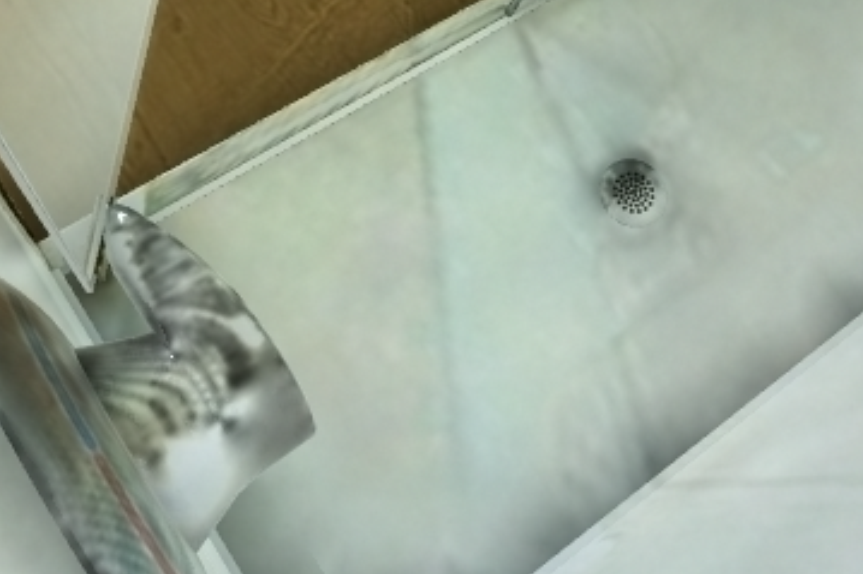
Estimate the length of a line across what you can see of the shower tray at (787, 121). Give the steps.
True size ≈ 67.4 cm
Opposite edges: (421, 72), (708, 434)
Apparent size = √((708 - 421)² + (434 - 72)²) = 462 px
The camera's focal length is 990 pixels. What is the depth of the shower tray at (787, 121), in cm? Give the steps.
Distance from the camera = focal length · true size / apparent size = 990 · 67.4 / 462 = 144.4 cm
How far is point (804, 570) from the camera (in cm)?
84.4
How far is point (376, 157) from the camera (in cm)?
145.5
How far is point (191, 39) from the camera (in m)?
1.48
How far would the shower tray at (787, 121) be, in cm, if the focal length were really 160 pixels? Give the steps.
Distance from the camera = focal length · true size / apparent size = 160 · 67.4 / 462 = 23.3 cm
